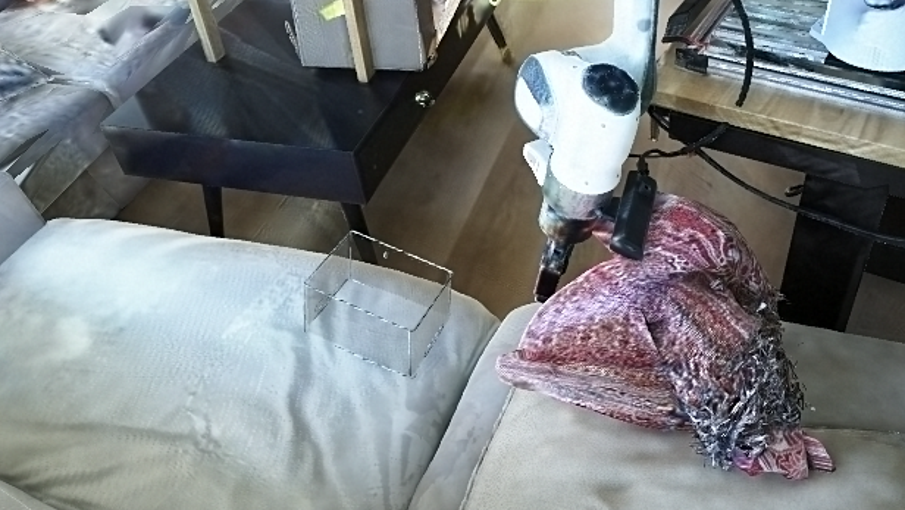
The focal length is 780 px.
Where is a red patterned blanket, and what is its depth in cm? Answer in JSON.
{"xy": [673, 344], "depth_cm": 92.1}
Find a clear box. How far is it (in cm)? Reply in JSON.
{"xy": [398, 318], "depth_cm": 115.0}
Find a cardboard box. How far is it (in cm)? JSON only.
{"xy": [404, 43], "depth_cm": 171.8}
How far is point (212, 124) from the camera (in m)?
1.666
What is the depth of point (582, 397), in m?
1.002
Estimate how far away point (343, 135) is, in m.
1.592
